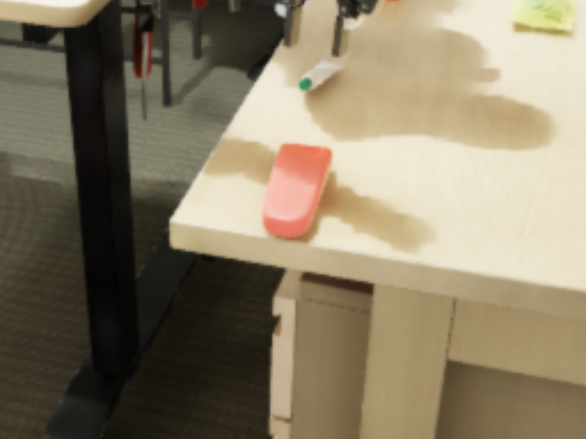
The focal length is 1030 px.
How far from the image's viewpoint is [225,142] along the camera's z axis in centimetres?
85.6

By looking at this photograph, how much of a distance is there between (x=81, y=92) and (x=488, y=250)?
0.738 metres

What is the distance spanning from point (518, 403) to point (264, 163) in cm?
28.1

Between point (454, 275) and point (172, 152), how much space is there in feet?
5.499

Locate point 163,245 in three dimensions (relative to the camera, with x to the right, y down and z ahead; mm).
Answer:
(-240, 49, 1897)

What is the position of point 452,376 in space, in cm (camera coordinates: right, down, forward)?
(12.8, 12.7, 85.1)

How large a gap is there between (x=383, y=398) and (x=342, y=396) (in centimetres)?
8.9

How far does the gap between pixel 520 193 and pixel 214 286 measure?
46.52 inches

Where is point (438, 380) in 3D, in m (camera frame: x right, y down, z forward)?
(0.109, 0.122, 0.791)

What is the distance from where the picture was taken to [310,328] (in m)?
0.865

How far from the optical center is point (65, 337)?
1.797 metres

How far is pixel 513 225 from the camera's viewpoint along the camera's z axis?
76.8 centimetres

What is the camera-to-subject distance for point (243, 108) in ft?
2.978

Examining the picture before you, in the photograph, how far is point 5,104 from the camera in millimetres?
2513

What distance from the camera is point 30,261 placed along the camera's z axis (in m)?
1.976

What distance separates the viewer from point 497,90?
95.1 cm

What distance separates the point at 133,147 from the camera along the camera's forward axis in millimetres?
2354
